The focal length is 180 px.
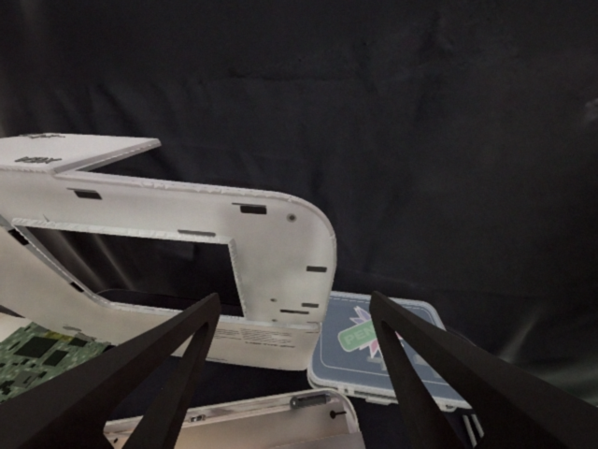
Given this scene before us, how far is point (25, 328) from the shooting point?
0.26 meters

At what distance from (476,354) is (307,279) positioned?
7.1 centimetres

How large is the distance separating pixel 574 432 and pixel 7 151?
0.23 m

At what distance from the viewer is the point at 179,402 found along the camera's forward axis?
0.07m

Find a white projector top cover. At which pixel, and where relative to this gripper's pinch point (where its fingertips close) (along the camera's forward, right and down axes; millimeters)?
[292,309], offset (22, -2, 15)

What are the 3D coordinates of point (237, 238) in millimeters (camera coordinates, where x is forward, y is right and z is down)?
(91, -31, 7)

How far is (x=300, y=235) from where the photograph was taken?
88 millimetres

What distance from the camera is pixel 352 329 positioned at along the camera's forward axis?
0.22 metres

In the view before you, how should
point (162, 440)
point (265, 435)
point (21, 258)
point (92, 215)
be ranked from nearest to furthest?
1. point (162, 440)
2. point (92, 215)
3. point (21, 258)
4. point (265, 435)

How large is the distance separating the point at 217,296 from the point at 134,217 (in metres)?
0.06

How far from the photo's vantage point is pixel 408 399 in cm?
7.1

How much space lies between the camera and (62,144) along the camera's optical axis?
0.362 feet

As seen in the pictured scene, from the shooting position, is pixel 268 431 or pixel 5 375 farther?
pixel 5 375

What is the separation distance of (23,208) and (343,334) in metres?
0.27

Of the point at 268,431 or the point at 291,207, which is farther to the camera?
the point at 268,431

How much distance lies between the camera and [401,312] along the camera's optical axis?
0.08 meters

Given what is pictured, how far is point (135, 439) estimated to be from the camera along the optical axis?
0.07 meters

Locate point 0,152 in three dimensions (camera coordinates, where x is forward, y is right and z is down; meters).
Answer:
(0.095, -0.160, -0.039)
